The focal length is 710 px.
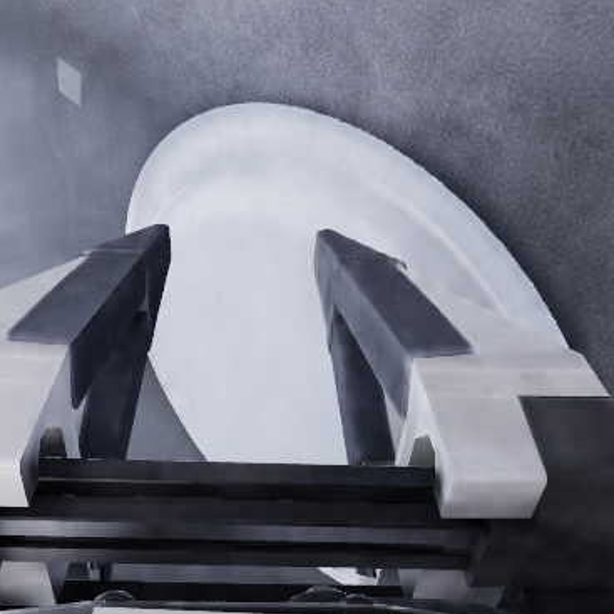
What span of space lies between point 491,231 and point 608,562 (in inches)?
5.94

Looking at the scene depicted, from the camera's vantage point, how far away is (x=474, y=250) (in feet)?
0.795

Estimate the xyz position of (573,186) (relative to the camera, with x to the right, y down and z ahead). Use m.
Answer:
(0.077, -0.035, 0.213)

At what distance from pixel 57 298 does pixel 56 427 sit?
0.080ft

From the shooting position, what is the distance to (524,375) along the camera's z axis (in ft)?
0.318

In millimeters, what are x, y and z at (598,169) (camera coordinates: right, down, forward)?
(82, -39, 206)

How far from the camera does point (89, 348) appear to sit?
0.102m

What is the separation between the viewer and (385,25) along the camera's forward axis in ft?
0.747

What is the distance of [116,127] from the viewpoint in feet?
1.141

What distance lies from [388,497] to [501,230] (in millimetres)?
157

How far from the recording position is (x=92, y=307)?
107 millimetres

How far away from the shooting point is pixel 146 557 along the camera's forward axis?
90mm

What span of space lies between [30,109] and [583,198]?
1.010 ft

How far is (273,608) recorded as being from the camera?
0.205ft

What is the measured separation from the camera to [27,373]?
0.089 metres

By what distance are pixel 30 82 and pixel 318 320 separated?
224 millimetres

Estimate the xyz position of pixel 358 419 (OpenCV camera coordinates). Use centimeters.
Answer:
(0.9, 2.1, 13.4)
